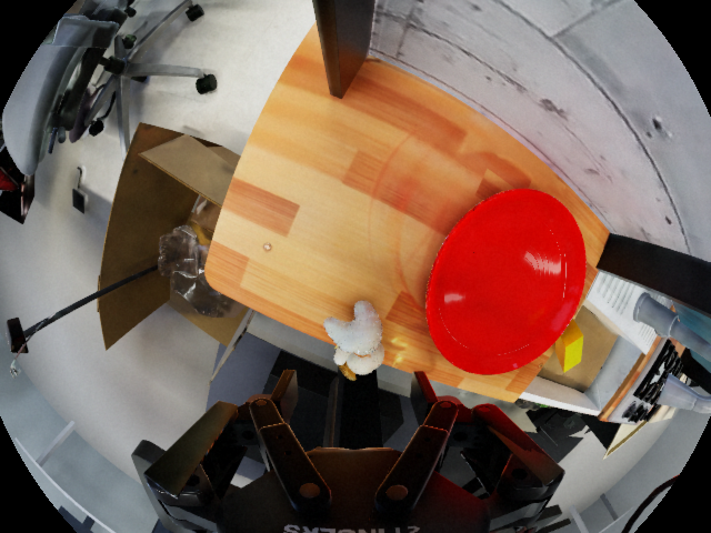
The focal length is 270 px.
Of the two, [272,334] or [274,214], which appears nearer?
[274,214]

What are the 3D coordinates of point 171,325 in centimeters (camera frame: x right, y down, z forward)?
(-75.4, 24.4, 89.1)

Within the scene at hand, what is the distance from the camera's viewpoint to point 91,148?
0.685 meters

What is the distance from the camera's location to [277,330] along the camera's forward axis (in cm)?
88.0

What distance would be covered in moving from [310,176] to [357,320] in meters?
0.120

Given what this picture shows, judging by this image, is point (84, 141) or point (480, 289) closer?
point (480, 289)

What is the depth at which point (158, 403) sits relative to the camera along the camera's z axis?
1.030 m

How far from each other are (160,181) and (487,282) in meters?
0.724

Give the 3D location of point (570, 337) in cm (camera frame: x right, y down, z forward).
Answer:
(23.2, 7.6, 21.4)

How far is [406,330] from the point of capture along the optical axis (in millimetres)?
238

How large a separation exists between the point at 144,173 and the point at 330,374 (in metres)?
0.845

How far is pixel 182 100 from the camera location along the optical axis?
66.6cm

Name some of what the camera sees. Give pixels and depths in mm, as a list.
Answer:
- red plate (479, 271): 218 mm
- small white toy (366, 337): 196 mm
- yellow block (570, 354): 210 mm

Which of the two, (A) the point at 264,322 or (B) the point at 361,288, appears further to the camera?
(A) the point at 264,322

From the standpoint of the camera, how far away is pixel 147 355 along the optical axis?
0.942 m

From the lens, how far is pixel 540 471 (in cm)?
5.4

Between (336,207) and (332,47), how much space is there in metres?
0.123

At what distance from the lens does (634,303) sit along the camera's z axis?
0.237 metres
